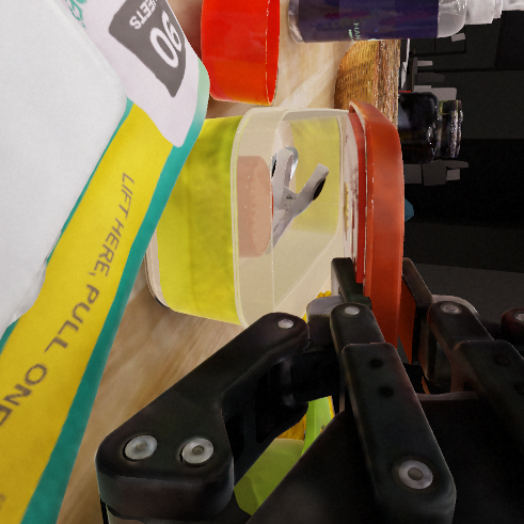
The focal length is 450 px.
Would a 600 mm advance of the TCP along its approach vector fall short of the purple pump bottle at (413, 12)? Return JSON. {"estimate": false}
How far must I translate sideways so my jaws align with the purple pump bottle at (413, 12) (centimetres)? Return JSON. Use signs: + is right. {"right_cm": 8}
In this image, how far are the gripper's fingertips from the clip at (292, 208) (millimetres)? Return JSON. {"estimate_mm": 191}
